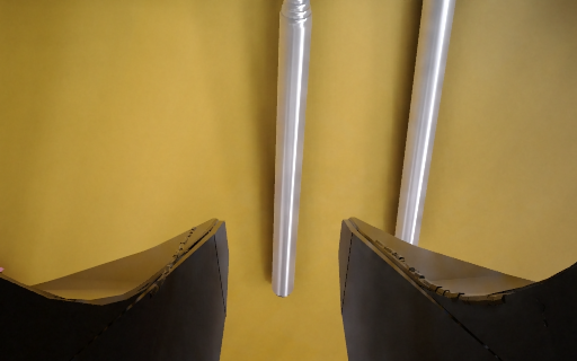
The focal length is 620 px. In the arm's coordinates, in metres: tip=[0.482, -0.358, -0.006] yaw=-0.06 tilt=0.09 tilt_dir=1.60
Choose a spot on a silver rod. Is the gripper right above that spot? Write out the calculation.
Silver rod: at (438, 11)
Spot straight below the gripper: (286, 39)
Gap right in the picture ≈ 0.044 m
Gap up in the picture ≈ 0.005 m
Picture right, in the arm's axes = (cos(yaw), sin(yaw)) = (cos(-0.06), sin(-0.06)) = (0.998, -0.060)
Picture up, in the arm's axes = (-sin(yaw), cos(yaw)) = (0.060, 0.998)
Move = gap right × picture right + gap up × picture up = 0.044 × (0.998, -0.060) + 0.005 × (0.060, 0.998) = (0.044, 0.002) m
New position = tip + move = (0.482, -0.358) + (0.044, 0.002) = (0.526, -0.356) m
Distance to move = √(0.044² + 0.002²) = 0.044 m
Lined up (within 0.02 m)? 0.044 ≥ 0.02, so no
